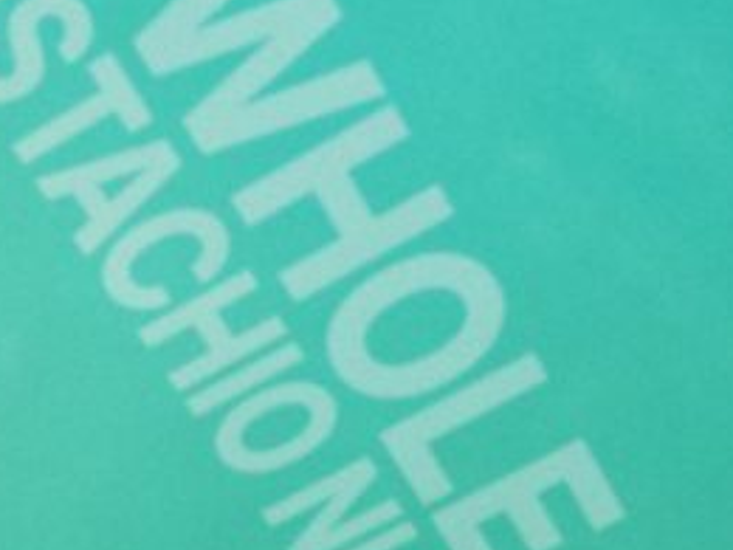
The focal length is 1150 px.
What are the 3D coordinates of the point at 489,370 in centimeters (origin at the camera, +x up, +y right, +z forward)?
(-0.6, 0.7, 7.1)

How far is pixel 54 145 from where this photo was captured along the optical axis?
63 millimetres

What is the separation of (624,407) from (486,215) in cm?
1.5

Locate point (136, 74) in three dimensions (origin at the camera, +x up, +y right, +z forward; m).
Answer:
(0.011, -0.013, 0.062)

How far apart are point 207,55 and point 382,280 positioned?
1.7cm

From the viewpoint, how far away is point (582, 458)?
7.4cm

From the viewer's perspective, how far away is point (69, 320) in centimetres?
6.7

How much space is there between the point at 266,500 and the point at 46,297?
0.019 metres

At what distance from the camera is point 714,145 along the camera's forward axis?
0.068 metres

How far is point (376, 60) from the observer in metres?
0.064

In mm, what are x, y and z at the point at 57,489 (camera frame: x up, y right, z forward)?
(-13, -19, 71)

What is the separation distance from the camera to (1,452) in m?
0.069

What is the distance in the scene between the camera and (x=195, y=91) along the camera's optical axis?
0.207 ft

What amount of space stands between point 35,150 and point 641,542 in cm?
4.5

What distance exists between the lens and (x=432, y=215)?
67 mm

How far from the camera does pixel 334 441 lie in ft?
0.234
